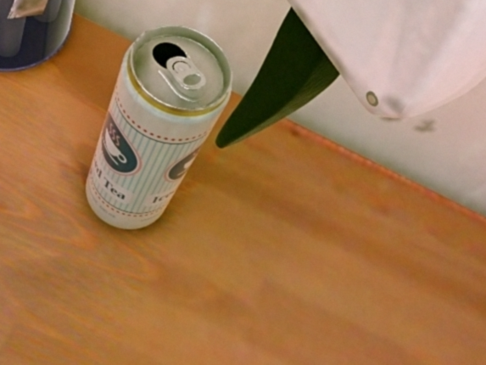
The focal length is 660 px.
**Question:** Let's figure out how wide the can is.
A. 5.4 cm B. 2.9 cm
**Answer:** A

**Question:** From the camera, how far is the can?
A. 17.1 cm B. 8.7 cm C. 33.4 cm
**Answer:** C

